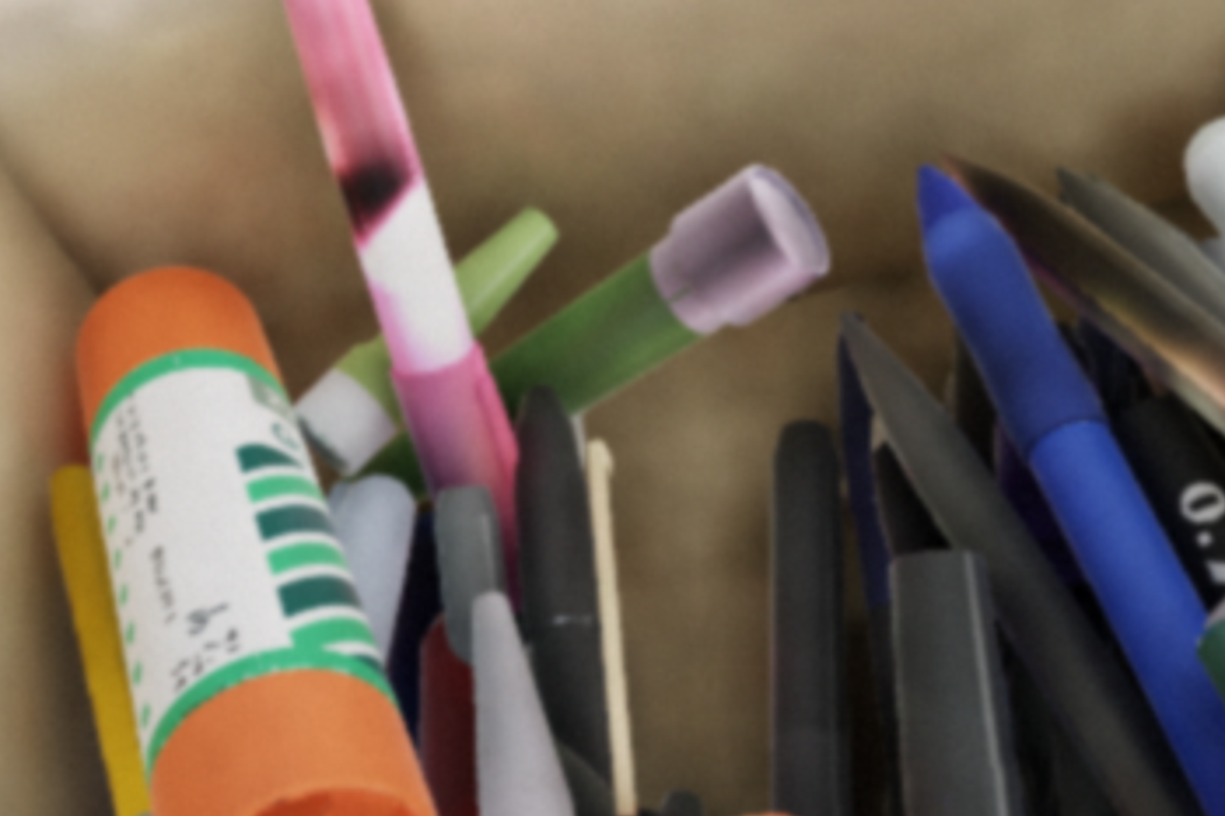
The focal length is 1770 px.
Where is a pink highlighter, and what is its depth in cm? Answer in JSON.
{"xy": [407, 306], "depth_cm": 22.0}
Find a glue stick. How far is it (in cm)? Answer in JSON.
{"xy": [264, 674], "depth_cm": 17.2}
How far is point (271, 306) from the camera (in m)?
0.267
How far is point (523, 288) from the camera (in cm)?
27.0
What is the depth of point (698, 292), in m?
0.226
